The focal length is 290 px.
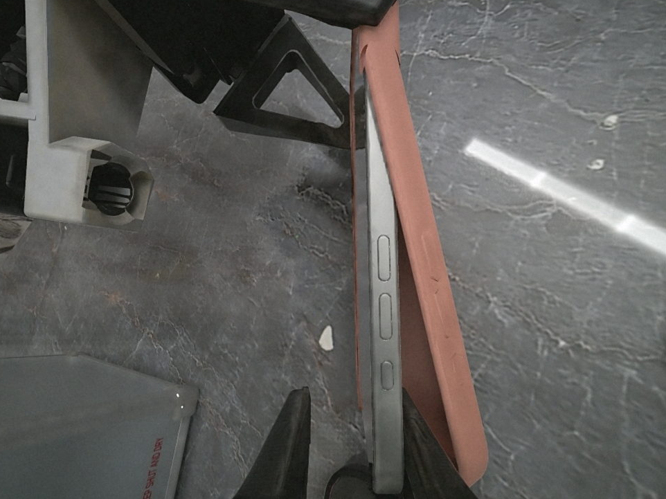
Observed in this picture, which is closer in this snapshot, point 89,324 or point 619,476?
point 619,476

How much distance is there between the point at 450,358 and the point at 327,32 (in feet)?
0.810

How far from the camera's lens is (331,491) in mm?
129

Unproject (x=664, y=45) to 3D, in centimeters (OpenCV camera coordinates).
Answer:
(14.1, -8.7, 12.1)

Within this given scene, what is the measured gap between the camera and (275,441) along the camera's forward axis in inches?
2.88

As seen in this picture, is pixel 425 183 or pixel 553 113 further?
pixel 553 113

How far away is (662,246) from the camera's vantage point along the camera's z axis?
0.106 meters

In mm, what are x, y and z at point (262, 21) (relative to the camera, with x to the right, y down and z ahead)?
(-35, -114, 144)

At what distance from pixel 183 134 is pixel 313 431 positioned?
27.3 cm

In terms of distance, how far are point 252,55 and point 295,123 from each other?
0.146ft

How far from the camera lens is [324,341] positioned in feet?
0.520

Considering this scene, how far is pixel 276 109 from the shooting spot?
0.225 m

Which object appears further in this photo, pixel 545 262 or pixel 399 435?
pixel 545 262

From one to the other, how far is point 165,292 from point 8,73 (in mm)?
156

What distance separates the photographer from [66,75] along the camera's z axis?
9.8 cm

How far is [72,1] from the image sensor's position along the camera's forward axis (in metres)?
0.098

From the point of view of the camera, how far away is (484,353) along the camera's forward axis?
4.87 inches

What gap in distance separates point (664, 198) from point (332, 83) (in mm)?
148

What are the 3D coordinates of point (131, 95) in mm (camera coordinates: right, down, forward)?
(-89, -68, 127)

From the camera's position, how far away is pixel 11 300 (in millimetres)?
360

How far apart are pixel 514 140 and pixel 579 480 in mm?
139

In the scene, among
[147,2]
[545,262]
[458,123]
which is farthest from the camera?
[458,123]

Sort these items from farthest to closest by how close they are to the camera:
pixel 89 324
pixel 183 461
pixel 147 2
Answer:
1. pixel 89 324
2. pixel 183 461
3. pixel 147 2
